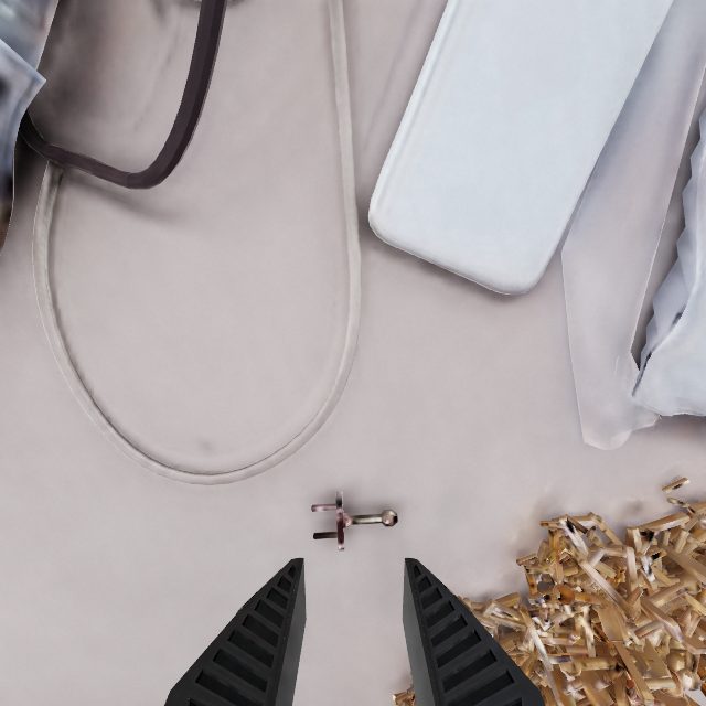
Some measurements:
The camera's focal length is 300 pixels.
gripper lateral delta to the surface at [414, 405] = 1.1 in to the right
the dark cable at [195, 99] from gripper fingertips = 6.6 in
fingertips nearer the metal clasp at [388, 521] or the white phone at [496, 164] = the metal clasp
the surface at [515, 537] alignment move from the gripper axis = 3.2 in to the right and 0.5 in down
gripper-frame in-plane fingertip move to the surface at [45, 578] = 6.2 in to the left and 1.5 in down
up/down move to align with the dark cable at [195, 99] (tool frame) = 6.4 in up
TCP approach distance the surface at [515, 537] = 1.5 in
